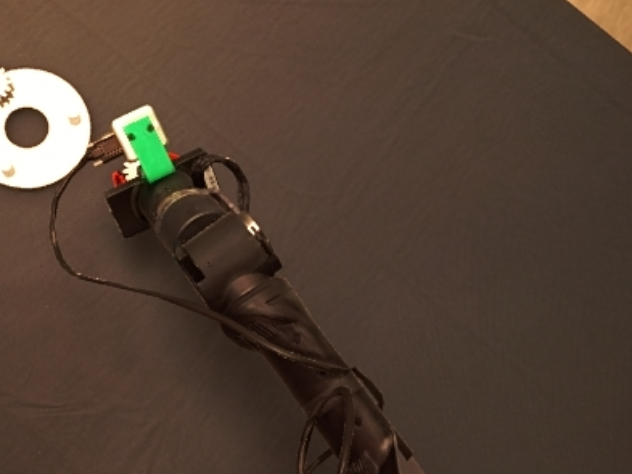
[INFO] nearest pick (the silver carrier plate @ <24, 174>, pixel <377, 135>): silver carrier plate @ <24, 174>
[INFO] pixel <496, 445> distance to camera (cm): 83.3
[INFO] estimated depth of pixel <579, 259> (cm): 89.9
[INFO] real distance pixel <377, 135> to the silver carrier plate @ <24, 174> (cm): 41.9
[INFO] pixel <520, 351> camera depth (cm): 85.9
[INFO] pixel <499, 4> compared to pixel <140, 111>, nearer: pixel <140, 111>
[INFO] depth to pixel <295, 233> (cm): 81.2
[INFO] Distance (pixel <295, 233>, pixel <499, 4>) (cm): 41.8
